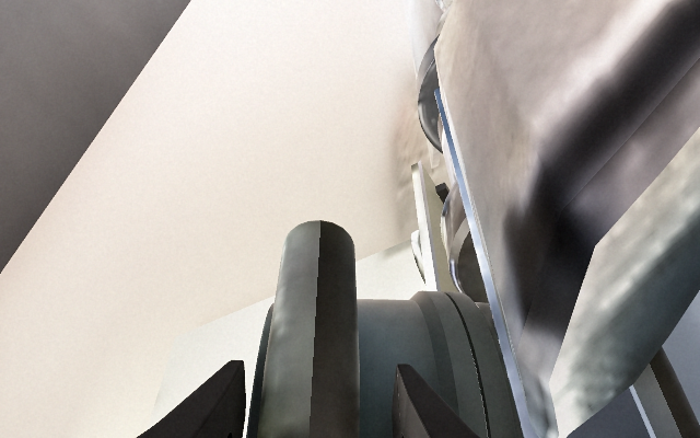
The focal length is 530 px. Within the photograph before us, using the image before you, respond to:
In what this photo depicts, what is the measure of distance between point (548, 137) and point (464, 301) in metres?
0.072

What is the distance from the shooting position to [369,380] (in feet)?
0.408

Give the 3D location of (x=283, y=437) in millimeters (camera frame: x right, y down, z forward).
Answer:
(-12, 40, 97)

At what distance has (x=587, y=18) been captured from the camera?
97 mm

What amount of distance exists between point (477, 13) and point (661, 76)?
2.69 inches

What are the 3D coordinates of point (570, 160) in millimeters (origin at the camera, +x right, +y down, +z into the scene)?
(35, -9, 83)

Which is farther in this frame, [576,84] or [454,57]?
[454,57]

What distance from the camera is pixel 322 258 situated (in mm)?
127

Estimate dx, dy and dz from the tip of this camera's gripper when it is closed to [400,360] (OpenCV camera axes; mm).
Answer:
(19, -1, 14)

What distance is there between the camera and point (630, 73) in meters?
0.082

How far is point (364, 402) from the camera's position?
12.0cm

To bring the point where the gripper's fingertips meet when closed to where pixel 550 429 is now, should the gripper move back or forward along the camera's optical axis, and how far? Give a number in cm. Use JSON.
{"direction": "back", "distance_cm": 2.1}

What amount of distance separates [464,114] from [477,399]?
0.226 ft

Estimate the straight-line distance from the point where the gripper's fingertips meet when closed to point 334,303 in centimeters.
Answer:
1.8

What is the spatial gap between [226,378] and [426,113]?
51.6 centimetres

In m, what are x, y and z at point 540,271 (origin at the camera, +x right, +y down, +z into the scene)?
(0.030, 0.008, 0.084)

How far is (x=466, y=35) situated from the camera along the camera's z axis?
5.60 inches

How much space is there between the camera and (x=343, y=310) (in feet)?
0.391

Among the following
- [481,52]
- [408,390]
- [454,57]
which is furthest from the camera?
[454,57]

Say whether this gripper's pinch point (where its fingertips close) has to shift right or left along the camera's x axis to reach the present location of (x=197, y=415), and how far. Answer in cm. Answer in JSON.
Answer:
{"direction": "left", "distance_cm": 1.7}

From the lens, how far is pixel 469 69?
0.136 m

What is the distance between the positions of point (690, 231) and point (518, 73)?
0.044m

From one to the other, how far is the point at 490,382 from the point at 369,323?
0.035 m

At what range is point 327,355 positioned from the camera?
108 millimetres

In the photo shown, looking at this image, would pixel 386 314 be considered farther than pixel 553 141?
Yes

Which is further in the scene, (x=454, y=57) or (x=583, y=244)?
(x=454, y=57)

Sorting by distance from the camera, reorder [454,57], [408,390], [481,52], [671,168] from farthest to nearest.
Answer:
[454,57]
[481,52]
[408,390]
[671,168]
